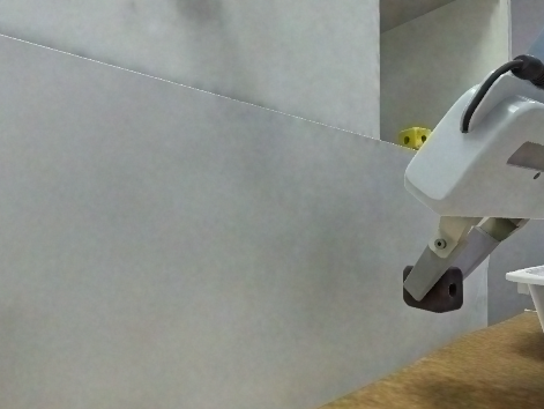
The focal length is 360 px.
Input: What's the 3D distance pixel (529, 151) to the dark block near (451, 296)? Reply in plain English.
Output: Around 0.138 m.
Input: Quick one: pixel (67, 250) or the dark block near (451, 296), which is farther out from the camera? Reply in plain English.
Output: The dark block near (451, 296) is further.
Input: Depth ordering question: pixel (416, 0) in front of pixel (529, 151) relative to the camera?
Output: No.
